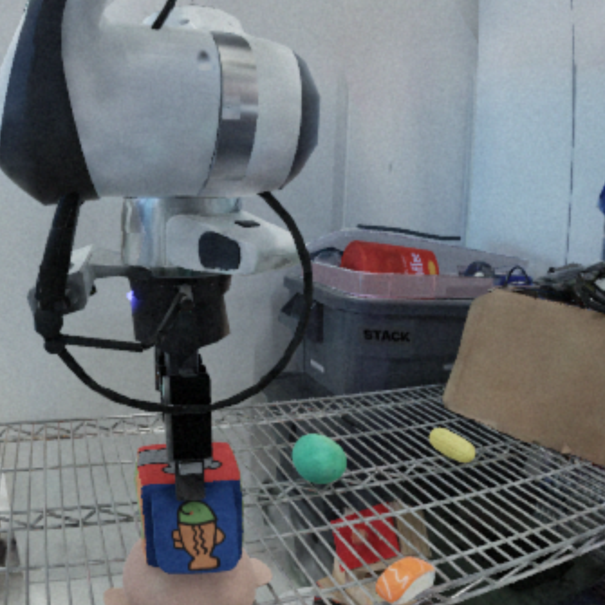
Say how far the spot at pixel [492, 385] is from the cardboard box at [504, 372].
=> Around 3 centimetres
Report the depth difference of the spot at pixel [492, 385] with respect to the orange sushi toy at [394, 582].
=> Around 44 centimetres
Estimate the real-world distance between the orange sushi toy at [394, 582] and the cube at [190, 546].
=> Around 19 centimetres
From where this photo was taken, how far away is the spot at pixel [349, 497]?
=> Around 132 centimetres
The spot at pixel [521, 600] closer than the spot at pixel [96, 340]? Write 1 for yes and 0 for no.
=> 0
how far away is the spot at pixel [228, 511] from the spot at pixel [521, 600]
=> Around 80 centimetres
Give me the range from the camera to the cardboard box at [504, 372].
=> Around 91 centimetres
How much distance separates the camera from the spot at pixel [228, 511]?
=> Around 43 centimetres
